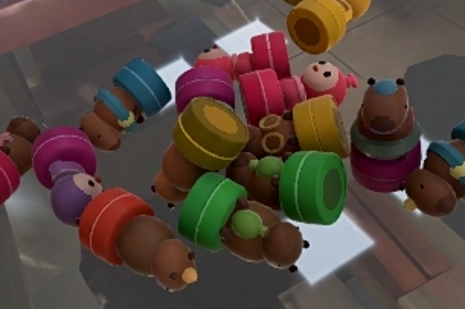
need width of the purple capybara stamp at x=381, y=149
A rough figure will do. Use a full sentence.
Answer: Side to side, the width of the purple capybara stamp at x=381, y=149 is about 2 centimetres.
